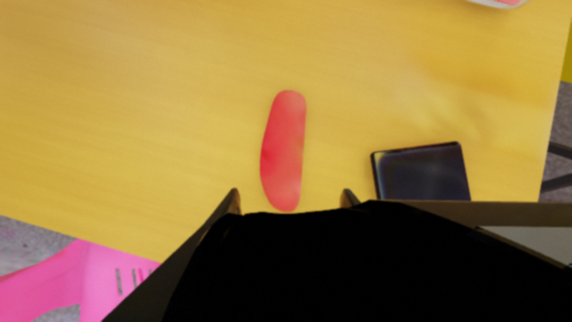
The gap between the jaw tips and the point at (282,107) is about 3.2 inches.
The Euclidean distance from the gripper fingertips to the point at (416,150) is 4.6 inches.
With respect to the fingers, the point at (269,164) is located on the left.
The distance from the camera to the point at (269,164) comes out to 6.3 inches.
